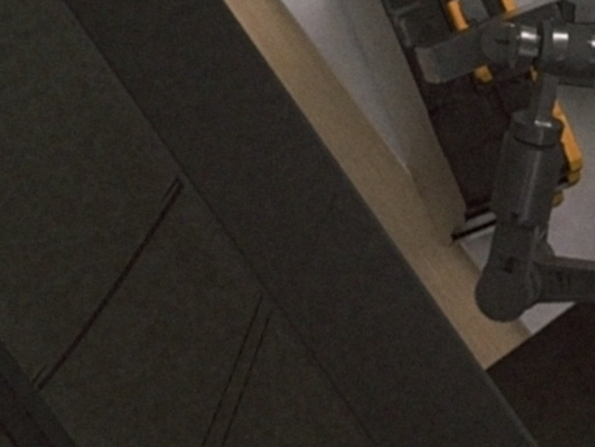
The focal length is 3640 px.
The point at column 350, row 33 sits 4.81m from the camera.
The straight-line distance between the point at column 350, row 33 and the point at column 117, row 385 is 0.81m.
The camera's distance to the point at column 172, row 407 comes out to 5.36m.
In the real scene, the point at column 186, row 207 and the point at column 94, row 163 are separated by 0.15m, point to point.
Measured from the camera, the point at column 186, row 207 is 5.42m away.
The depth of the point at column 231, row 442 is 5.36m.
